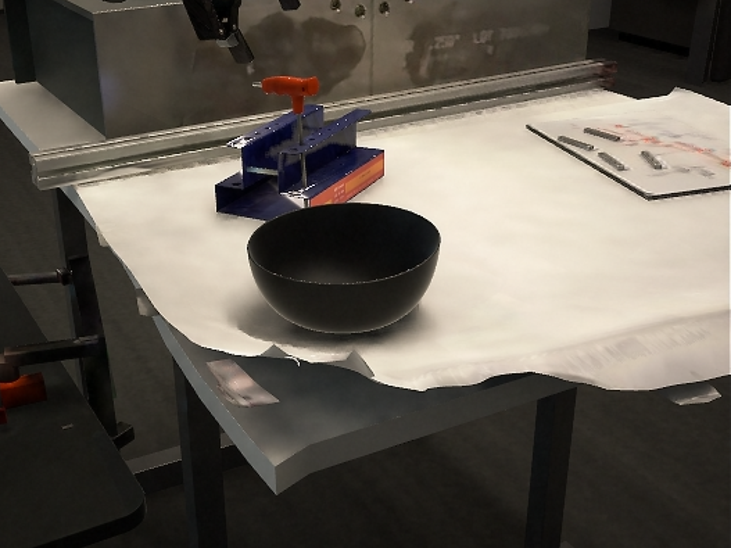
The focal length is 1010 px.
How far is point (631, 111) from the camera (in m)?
1.45
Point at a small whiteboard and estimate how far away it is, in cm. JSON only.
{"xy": [690, 154], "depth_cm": 125.2}
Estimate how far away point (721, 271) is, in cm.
94.3
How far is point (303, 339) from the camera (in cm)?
86.3
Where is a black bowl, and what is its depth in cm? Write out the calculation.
Pixel: (372, 283)
Opposite edges: (251, 267), (435, 267)
Size in pixels = 435 - 251 = 184 px
True size: about 15.6 cm
Depth = focal length * true size / size in pixels = 1010 * 15.6 / 184 = 85.6 cm
